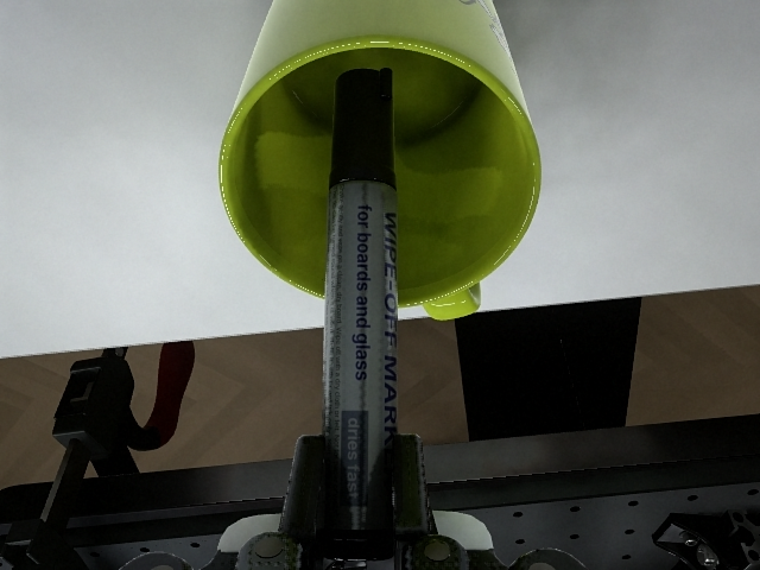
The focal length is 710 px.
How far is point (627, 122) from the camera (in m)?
0.277
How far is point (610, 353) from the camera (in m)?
0.775
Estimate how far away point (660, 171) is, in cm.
29.2
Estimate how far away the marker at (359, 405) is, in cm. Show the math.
Actual span ≈ 9.0 cm
Endpoints: (359, 180), (359, 561)
Apparent span = 561 − 180 = 381 px
Depth = focal length × actual span / apparent span = 710 × 9.0 / 381 = 16.8 cm
